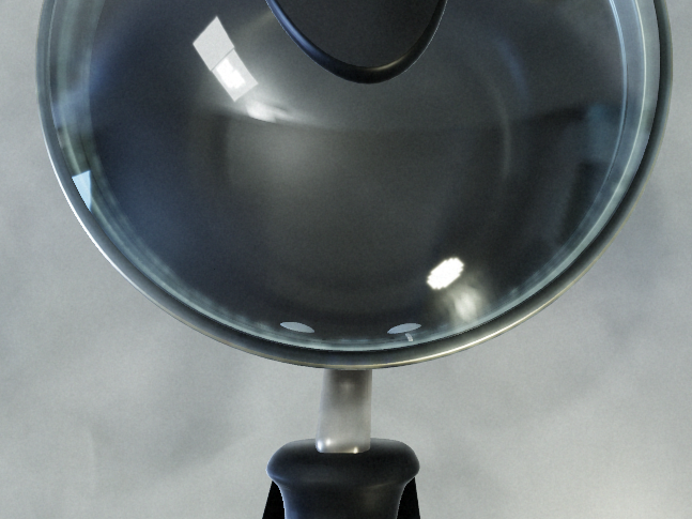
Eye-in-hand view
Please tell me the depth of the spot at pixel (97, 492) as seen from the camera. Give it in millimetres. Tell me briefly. The depth is 211 millimeters.
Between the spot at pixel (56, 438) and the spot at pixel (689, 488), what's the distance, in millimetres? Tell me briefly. About 285 millimeters apart.
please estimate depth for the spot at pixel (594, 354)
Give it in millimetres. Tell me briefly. Approximately 188 millimeters.
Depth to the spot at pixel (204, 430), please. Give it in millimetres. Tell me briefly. About 207 millimeters.
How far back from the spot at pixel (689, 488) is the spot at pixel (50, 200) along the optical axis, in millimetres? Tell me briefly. My estimate is 45 millimeters.
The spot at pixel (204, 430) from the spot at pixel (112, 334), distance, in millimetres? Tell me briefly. Close to 64 millimeters.
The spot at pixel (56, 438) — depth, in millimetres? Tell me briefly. The spot at pixel (56, 438) sits about 215 millimeters away.
